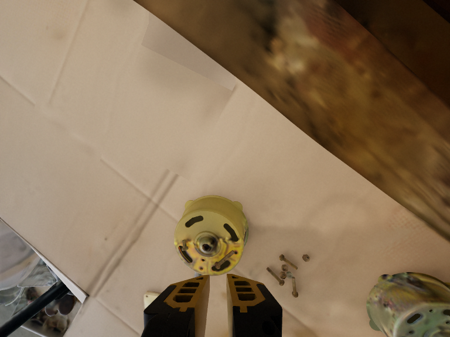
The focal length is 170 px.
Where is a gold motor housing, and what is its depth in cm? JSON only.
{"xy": [207, 226], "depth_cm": 16.8}
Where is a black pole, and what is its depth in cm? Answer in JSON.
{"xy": [46, 298], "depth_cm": 58.4}
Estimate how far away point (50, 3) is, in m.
0.194
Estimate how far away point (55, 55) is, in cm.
20.2
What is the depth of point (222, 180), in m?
0.192
